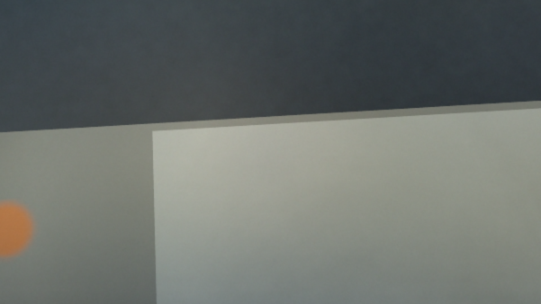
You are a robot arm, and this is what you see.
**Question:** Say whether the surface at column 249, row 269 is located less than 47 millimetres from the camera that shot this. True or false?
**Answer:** False

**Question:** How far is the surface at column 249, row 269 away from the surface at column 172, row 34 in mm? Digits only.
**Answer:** 47

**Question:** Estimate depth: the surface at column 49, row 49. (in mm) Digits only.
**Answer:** 65

